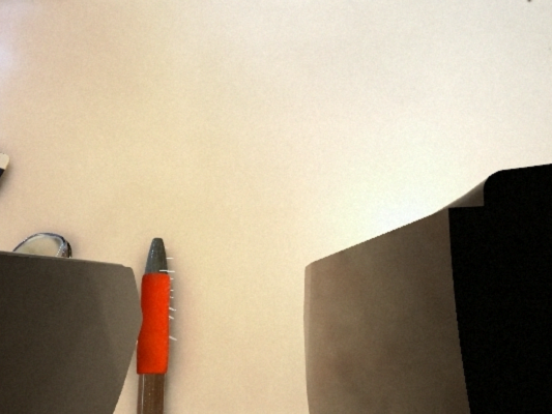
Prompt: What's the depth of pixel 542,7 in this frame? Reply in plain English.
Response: The picture puts pixel 542,7 at a depth of 0.235 m.

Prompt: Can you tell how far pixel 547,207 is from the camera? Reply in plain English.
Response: Pixel 547,207 lies at roughly 0.021 m from the camera.

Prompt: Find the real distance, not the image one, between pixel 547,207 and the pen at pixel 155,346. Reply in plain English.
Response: Pixel 547,207 and the pen at pixel 155,346 sit about 0.196 m from each other.

